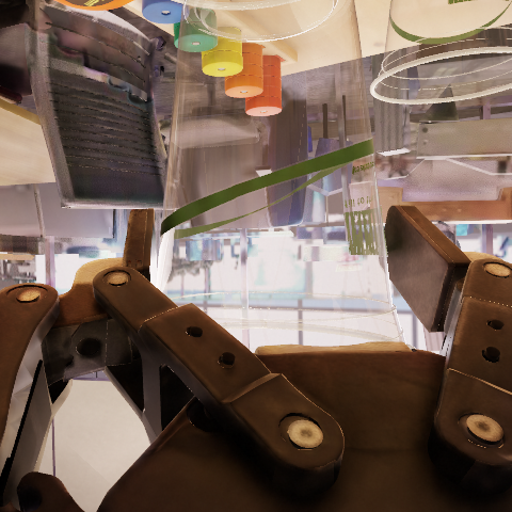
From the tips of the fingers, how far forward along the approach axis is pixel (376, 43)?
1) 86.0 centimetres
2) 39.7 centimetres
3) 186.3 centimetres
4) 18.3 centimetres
2
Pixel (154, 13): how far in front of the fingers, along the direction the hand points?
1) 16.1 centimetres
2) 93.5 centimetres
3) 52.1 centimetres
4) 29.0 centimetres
4
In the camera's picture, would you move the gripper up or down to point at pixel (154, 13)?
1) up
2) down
1
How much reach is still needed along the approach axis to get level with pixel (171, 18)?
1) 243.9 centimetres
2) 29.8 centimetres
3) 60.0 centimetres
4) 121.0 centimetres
2
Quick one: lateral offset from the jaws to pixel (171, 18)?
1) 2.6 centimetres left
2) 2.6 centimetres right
1
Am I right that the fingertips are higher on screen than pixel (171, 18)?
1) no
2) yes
1
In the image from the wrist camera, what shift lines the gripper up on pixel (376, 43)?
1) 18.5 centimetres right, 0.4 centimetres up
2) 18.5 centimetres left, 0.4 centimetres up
1
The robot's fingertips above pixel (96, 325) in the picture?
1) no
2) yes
2
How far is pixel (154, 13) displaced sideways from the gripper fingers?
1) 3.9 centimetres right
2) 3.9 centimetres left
2
